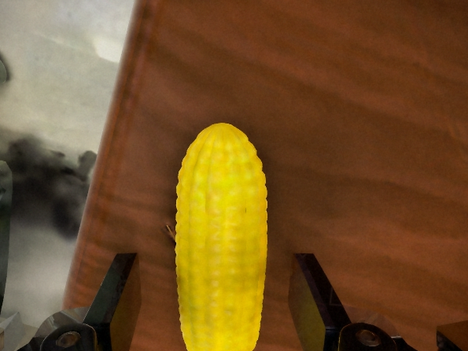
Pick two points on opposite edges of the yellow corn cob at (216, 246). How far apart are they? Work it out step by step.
Physical span ≈ 2.9 cm
Opposite edges: (175, 246), (266, 246)
Apparent span = 266 − 175 = 91 px
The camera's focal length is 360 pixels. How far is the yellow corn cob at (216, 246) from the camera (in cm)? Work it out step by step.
Distance from the camera = focal length × physical span ÷ apparent span = 360 × 2.9 ÷ 91 = 11.5 cm
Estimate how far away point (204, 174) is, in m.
0.100
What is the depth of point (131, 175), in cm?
12.7
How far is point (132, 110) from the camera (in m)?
0.120
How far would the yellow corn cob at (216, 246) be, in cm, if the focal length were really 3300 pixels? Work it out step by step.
Distance from the camera = focal length × physical span ÷ apparent span = 3300 × 2.9 ÷ 91 = 105.2 cm
